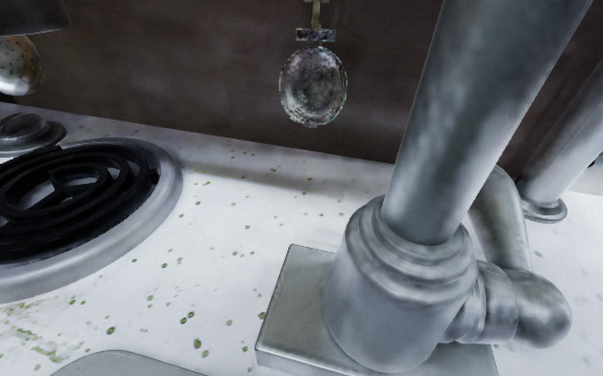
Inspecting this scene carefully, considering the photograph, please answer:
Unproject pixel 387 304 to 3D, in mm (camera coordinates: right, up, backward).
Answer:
(22, -29, -65)

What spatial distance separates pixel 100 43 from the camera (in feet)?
0.69

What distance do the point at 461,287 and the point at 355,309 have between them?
3.0 cm

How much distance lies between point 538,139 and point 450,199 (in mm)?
182

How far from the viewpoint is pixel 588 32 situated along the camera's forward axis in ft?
0.42

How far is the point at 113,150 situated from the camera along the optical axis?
0.648 ft

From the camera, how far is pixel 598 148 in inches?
5.33

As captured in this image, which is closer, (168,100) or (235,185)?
(235,185)

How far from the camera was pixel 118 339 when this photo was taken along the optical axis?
0.388ft

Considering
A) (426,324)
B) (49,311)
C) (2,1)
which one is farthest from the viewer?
(49,311)

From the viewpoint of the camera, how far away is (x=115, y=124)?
257 mm

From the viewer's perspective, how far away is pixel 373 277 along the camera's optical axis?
0.215 ft

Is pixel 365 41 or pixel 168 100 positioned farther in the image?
pixel 168 100

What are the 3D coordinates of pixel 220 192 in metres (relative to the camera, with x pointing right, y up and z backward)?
(-0.057, -0.003, -0.187)

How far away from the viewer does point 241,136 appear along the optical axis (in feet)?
0.77

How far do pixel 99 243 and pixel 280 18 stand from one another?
0.17m

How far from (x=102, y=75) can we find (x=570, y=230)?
1.251 ft
